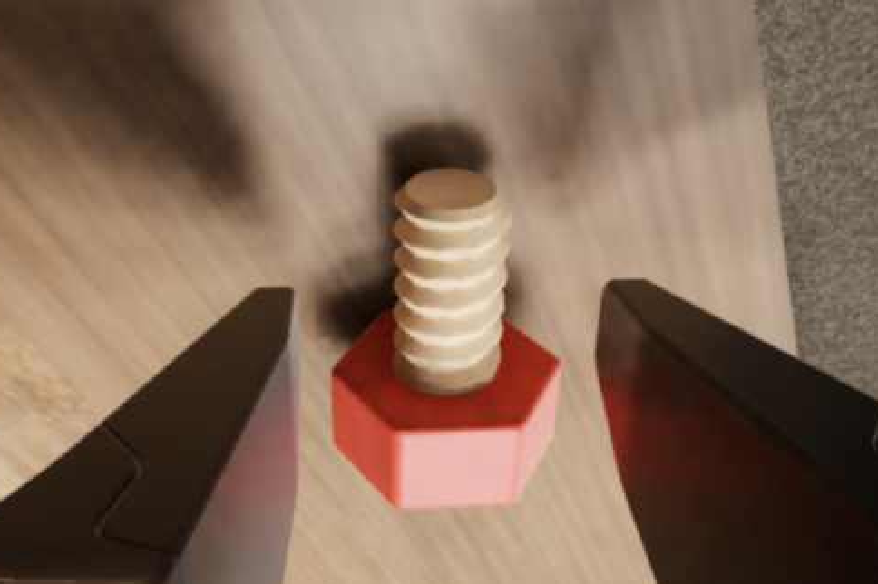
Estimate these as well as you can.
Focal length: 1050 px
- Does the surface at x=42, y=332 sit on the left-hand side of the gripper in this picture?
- Yes.
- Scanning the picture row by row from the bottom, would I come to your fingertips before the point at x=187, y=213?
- Yes.
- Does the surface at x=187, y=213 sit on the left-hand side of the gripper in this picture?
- Yes.
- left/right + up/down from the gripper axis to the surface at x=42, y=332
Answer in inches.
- Move 1.9 in left and 0.5 in down.
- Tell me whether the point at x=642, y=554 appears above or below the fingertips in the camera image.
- In the camera image, the point at x=642, y=554 is below the fingertips.
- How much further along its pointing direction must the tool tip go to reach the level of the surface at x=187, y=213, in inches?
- Estimated 0.6 in.
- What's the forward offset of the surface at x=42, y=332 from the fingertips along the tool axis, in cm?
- That'd be 2.0 cm.
